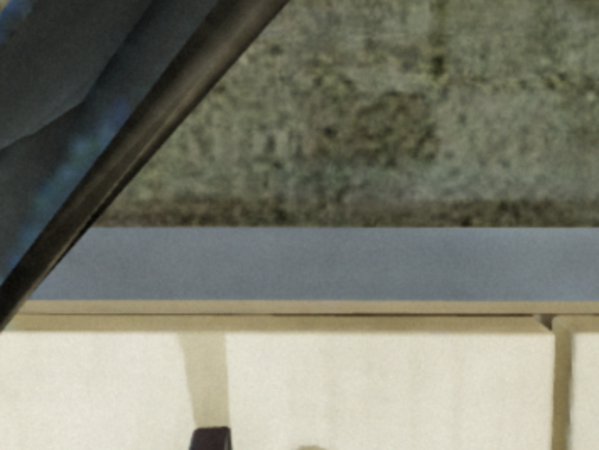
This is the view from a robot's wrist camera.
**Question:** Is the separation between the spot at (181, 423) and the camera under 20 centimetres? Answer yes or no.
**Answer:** Yes.

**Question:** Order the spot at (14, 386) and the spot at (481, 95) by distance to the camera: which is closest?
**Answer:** I'd say the spot at (14, 386).

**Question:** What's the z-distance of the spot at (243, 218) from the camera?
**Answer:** About 46.1 centimetres.

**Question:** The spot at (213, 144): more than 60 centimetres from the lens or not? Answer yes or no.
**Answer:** No.

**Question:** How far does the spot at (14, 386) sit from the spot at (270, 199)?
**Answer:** About 29.8 centimetres.

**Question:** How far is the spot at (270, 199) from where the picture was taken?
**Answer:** Its depth is about 45.9 centimetres.

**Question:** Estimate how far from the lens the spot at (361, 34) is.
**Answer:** Its depth is about 45.1 centimetres.

